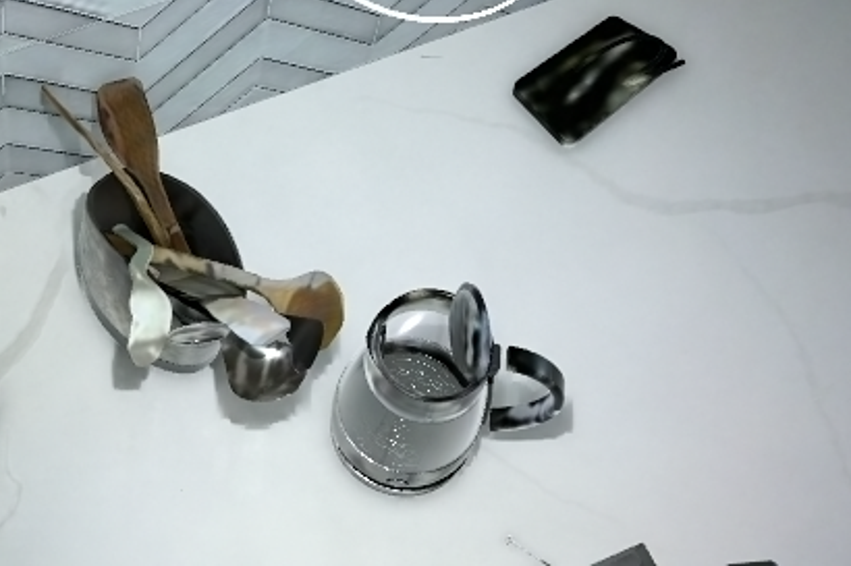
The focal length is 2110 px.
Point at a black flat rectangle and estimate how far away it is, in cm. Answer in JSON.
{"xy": [598, 98], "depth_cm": 246.4}
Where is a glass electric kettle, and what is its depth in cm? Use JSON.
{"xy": [432, 372], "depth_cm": 225.3}
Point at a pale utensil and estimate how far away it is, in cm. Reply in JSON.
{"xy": [144, 336], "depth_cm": 211.2}
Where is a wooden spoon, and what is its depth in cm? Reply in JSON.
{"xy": [146, 212], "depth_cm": 222.5}
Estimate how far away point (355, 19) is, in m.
2.36
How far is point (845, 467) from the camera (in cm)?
230.5
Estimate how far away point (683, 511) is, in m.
2.26
